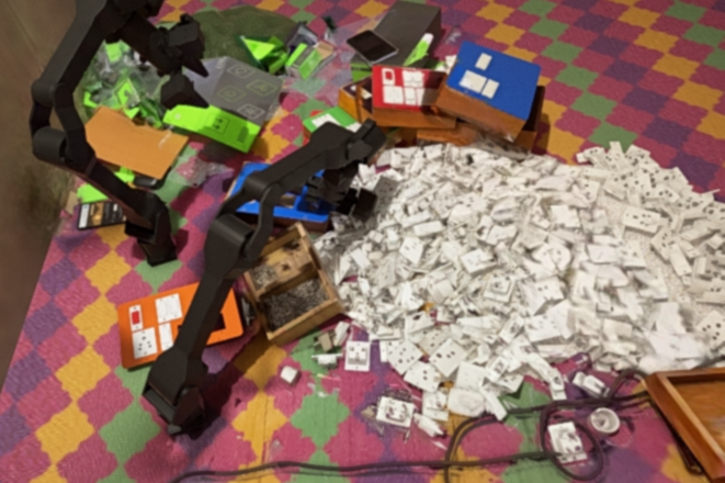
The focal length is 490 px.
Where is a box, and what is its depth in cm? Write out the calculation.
Location: (508, 80)
Edges: (449, 70), (531, 105)
Size in the image = √((531 - 449)² + (105 - 70)²) = 89 px
Actual size ≈ 17.3 cm
Depth = focal length × actual size / size in the image = 490 × 17.3 / 89 = 95.2 cm
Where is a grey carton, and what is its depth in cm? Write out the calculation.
Location: (415, 40)
Edges: (374, 27), (425, 64)
Size in the image = √((425 - 374)² + (64 - 27)²) = 63 px
Actual size ≈ 17.6 cm
Depth = focal length × actual size / size in the image = 490 × 17.6 / 63 = 136.9 cm
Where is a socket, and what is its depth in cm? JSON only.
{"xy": [406, 359], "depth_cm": 87.8}
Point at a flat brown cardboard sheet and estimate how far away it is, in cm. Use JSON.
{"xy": [148, 157], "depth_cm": 127.6}
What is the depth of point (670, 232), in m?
0.913
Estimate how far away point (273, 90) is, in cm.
135.5
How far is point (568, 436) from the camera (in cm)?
78.3
